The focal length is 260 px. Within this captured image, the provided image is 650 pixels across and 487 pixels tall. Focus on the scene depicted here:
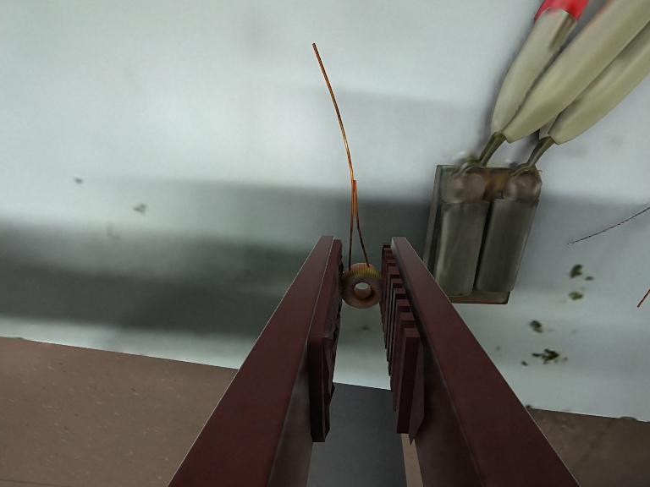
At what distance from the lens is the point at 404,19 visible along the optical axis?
96 mm

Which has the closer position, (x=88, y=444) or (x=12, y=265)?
(x=12, y=265)

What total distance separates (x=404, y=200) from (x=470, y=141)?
3.7cm

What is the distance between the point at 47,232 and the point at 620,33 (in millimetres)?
244

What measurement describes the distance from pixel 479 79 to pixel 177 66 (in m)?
0.12

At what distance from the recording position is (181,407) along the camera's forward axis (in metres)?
1.28

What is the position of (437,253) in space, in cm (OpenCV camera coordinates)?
(5.3, 0.4, 11.4)

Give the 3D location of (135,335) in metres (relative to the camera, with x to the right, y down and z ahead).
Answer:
(-0.103, 0.052, 0.167)

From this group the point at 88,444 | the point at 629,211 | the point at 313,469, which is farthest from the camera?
the point at 88,444

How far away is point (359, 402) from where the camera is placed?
368mm

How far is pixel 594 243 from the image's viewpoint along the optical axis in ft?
0.37

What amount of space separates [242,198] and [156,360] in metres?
1.34

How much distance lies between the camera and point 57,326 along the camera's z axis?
172 mm

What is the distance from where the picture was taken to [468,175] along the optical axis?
0.10m

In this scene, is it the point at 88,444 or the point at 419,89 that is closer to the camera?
the point at 419,89

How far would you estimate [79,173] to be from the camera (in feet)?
0.45

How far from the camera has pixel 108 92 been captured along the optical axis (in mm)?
122
